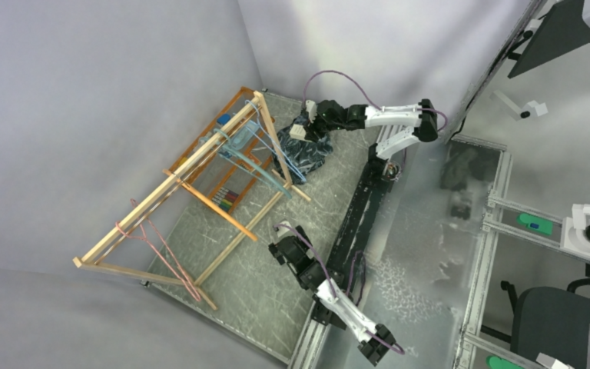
### Depth-wise, the spot at pixel 501,307 or the orange hanger near 253,237: which comes first? Answer in a sentence.
The spot at pixel 501,307 and the orange hanger near 253,237 differ in depth, and the closer of them is the orange hanger near 253,237.

### which one is more distant the teal hanger near 225,147 or the spot at pixel 260,237
Answer in a sentence.
Between the teal hanger near 225,147 and the spot at pixel 260,237, the one lying at greater depth is the spot at pixel 260,237.

### is the wooden clothes rack near 111,268 nearer to camera compared to the spot at pixel 395,114
Yes.

### I'm trying to tell which is farther from the camera, the spot at pixel 257,191 or the spot at pixel 213,297. Answer in a sentence.
In terms of distance to the camera, between the spot at pixel 257,191 and the spot at pixel 213,297 the larger belongs to the spot at pixel 257,191.

### What is the depth separation between the spot at pixel 39,137 and the spot at pixel 206,75, the farther of the two? Answer in a sentence.
The distance from the camera to the spot at pixel 206,75 minus the distance to the spot at pixel 39,137 comes out to 455 mm.

### Judging from the image, how far is the spot at pixel 260,237 from the teal hanger near 225,147? Answer in a sentence.
The segment joining the spot at pixel 260,237 and the teal hanger near 225,147 has a length of 536 mm.

